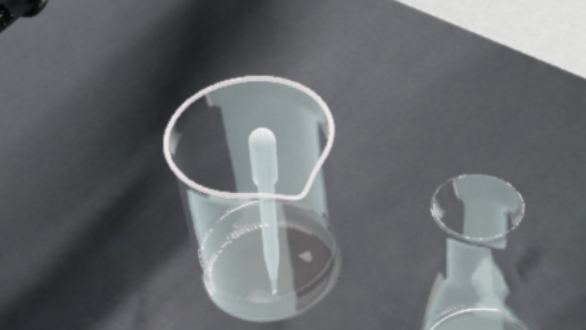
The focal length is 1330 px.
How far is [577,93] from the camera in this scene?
901mm

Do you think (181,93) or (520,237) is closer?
(520,237)

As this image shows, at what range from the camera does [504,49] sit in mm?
939

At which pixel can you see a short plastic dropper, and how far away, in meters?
(267,164), 0.676 meters

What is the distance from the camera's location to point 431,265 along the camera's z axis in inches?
31.77

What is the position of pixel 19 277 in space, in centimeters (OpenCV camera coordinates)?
(-17.1, 7.0, 83.3)

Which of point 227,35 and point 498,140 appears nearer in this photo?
point 498,140

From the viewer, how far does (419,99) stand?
91.2cm

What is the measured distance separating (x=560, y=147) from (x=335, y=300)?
0.623 feet

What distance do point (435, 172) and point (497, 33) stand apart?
4.147 feet

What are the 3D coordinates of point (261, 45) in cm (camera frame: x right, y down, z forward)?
(-2.3, -8.7, 96.8)

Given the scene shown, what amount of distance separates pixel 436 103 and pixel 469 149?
1.99 inches

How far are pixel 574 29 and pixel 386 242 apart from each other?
4.381ft

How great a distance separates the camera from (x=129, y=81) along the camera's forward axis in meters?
0.954

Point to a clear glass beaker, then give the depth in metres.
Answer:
(250, 270), 0.748 metres

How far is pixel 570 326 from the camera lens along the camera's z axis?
2.509 feet

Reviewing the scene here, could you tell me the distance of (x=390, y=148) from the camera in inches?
34.69

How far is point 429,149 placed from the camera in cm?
87.7

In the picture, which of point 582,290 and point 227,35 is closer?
point 582,290
